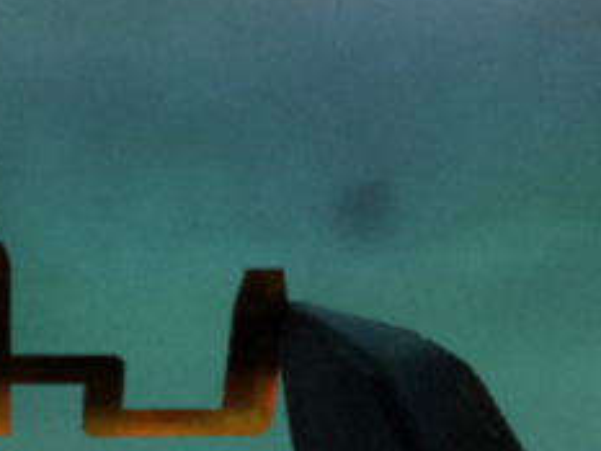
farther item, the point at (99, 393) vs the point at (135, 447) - The point at (135, 447)
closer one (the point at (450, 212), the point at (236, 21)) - The point at (236, 21)
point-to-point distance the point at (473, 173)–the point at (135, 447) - 6.9 centimetres
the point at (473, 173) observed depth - 14.7 centimetres
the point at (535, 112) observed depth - 14.5 centimetres
